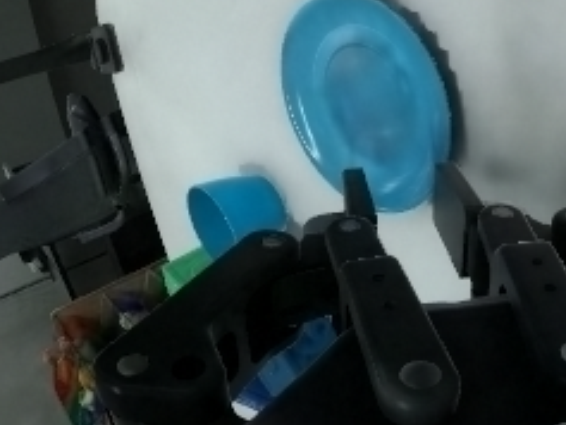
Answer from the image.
Who's farther from the camera here, the spot at pixel (268, 290) or the blue saucer at (364, 58)?

The blue saucer at (364, 58)

how far away is the chair at (37, 192) from the camera in this shot

165.7 cm

am i right that the spot at pixel (70, 223) is further from camera than the spot at pixel (323, 146)
True or false?

True

Is the spot at pixel (230, 254) at a shallower depth than the spot at pixel (39, 218)? True or false?

True

For the log: distance between the blue saucer at (364, 58) and the spot at pixel (230, 254)?

12.3 cm

